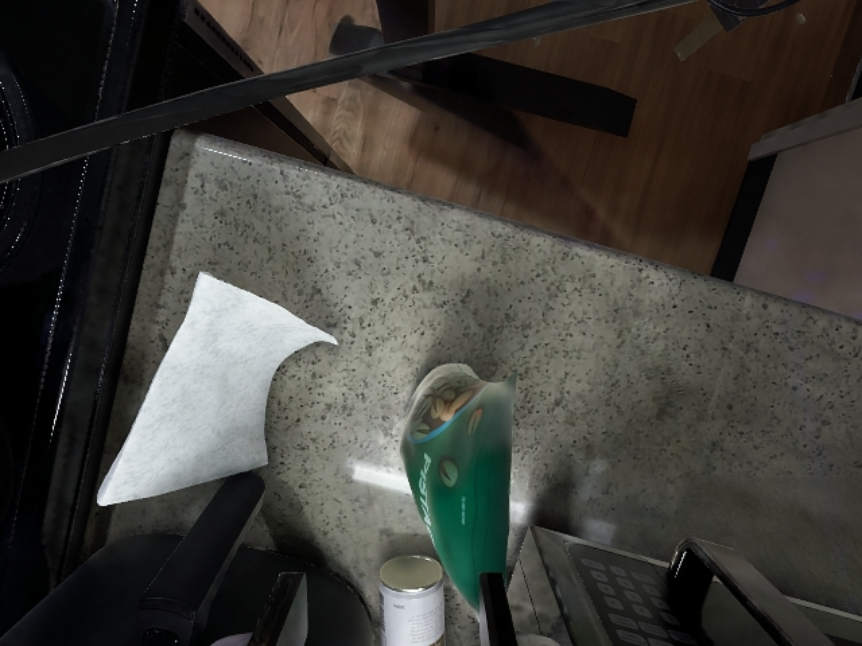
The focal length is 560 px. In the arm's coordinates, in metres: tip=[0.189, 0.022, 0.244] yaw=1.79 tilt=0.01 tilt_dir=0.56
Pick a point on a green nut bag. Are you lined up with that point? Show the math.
Green nut bag: pixel (470, 451)
Where the gripper would land: (412, 414)
Gap right in the image ≈ 0.034 m
Gap up in the image ≈ 0.002 m
Image right, in the arm's axes = (cos(yaw), sin(yaw)) = (cos(1.79), sin(1.79)) = (-0.217, 0.976)
Image up, in the arm's axes = (-sin(yaw), cos(yaw)) = (-0.976, -0.217)
Move = gap right × image right + gap up × image up = 0.034 × (-0.217, 0.976) + 0.002 × (-0.976, -0.217) = (-0.009, 0.033) m
Target = tip + move = (0.189, 0.022) + (-0.009, 0.033) = (0.180, 0.055) m
Length of the move = √((-0.009)² + 0.033²) = 0.034 m
Lined up (within 0.02 m)? 0.034 ≥ 0.02, so no
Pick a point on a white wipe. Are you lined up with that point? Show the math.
White wipe: pixel (225, 327)
Where the gripper would land: (412, 414)
Gap right in the image ≈ -0.117 m
Gap up in the image ≈ 0.064 m
Image right, in the arm's axes = (cos(yaw), sin(yaw)) = (cos(1.79), sin(1.79)) = (-0.217, 0.976)
Image up, in the arm's axes = (-sin(yaw), cos(yaw)) = (-0.976, -0.217)
Move = gap right × image right + gap up × image up = -0.117 × (-0.217, 0.976) + 0.064 × (-0.976, -0.217) = (-0.037, -0.128) m
Target = tip + move = (0.189, 0.022) + (-0.037, -0.128) = (0.152, -0.106) m
Length of the move = √((-0.037)² + (-0.128)²) = 0.133 m
Lined up (within 0.02 m)? 0.133 ≥ 0.02, so no
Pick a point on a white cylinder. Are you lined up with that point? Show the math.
White cylinder: pixel (416, 583)
Where the gripper would land: (412, 414)
Gap right in the image ≈ 0.000 m
Gap up in the image ≈ -0.151 m
Image right, in the arm's axes = (cos(yaw), sin(yaw)) = (cos(1.79), sin(1.79)) = (-0.217, 0.976)
Image up, in the arm's axes = (-sin(yaw), cos(yaw)) = (-0.976, -0.217)
Move = gap right × image right + gap up × image up = 0.000 × (-0.217, 0.976) + (-0.151) × (-0.976, -0.217) = (0.147, 0.033) m
Target = tip + move = (0.189, 0.022) + (0.147, 0.033) = (0.336, 0.055) m
Length of the move = √(0.147² + 0.033²) = 0.151 m
Lined up (within 0.02 m)? 0.151 ≥ 0.02, so no
